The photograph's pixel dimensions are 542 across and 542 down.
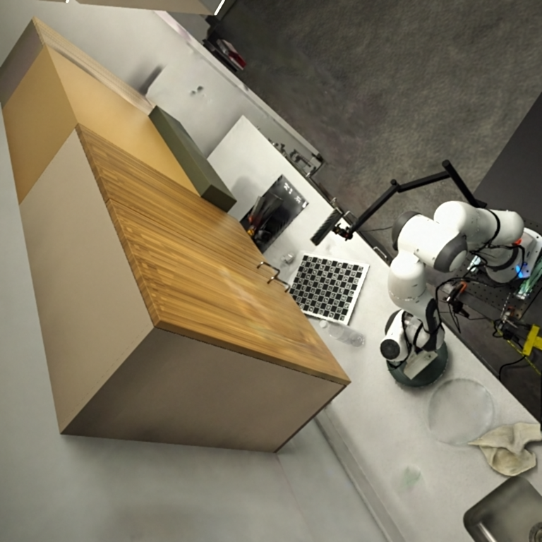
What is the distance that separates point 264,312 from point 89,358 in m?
0.521

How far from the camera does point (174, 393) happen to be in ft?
3.659

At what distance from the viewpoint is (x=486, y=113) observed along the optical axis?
3.034 metres

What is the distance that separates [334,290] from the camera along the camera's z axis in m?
2.229

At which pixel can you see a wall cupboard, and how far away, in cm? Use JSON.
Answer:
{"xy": [154, 378], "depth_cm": 104.8}

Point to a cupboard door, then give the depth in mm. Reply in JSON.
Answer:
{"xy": [181, 289], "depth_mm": 1115}

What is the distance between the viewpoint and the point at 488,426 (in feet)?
5.456

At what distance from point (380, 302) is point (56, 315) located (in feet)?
4.374

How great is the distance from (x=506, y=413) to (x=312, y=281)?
1.011 meters

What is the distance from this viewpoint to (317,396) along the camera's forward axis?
145.0 cm

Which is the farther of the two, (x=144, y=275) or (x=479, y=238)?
(x=479, y=238)

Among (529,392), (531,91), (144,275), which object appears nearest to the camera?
(144,275)

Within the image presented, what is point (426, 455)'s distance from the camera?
175.8cm

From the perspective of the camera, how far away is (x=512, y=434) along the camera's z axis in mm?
1608

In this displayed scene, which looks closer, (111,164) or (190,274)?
(190,274)

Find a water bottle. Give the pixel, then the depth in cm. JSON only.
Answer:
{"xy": [333, 330], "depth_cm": 188.5}

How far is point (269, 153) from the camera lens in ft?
9.389

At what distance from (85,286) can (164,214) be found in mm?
368

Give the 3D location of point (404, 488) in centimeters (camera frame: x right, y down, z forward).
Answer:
(48.7, 79.7, 176.8)

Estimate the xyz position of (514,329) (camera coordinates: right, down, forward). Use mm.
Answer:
(883, 213, 1748)

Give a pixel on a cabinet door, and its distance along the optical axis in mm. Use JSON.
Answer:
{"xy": [145, 181], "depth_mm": 1562}

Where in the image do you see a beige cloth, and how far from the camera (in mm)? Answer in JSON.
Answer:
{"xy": [498, 454], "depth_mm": 1609}
